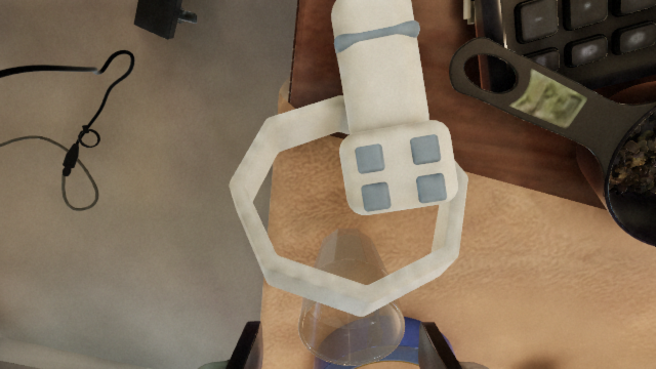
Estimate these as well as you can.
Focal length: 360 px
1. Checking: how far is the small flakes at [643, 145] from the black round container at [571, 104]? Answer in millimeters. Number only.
71
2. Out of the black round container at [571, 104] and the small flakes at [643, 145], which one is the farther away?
small flakes
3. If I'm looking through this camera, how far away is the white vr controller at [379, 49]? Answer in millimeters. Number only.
135
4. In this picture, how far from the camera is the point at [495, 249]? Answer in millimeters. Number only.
224
